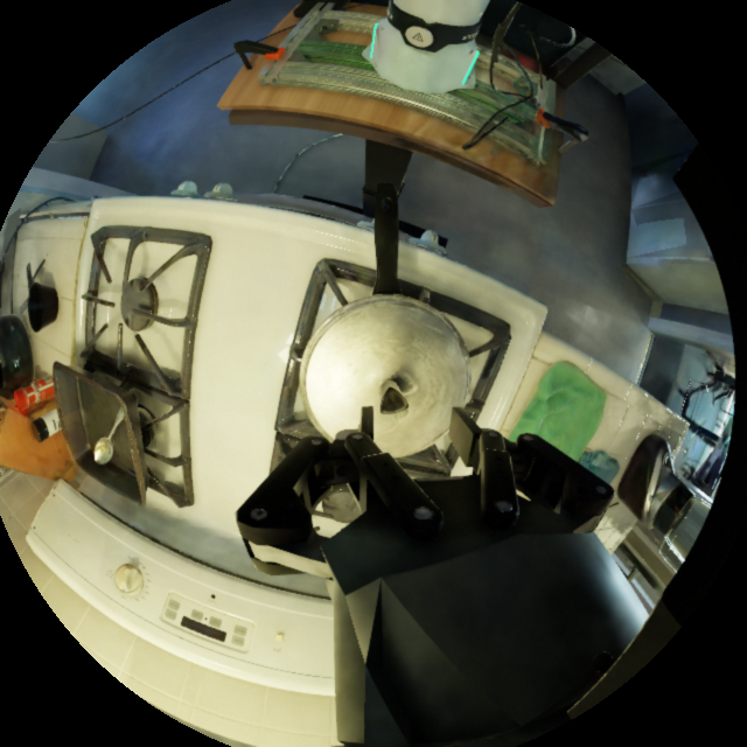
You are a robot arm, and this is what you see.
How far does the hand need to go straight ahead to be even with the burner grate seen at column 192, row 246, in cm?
approximately 13.7 centimeters
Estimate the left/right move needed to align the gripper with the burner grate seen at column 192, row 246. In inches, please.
9.4 inches to the left
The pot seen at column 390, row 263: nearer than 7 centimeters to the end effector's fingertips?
no
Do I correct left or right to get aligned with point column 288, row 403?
left
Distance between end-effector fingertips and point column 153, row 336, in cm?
approximately 41.2 centimeters
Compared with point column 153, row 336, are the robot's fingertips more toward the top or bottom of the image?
bottom
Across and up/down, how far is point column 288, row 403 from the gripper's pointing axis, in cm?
12.9 centimeters to the left, 5.6 centimeters down
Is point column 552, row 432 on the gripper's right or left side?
right
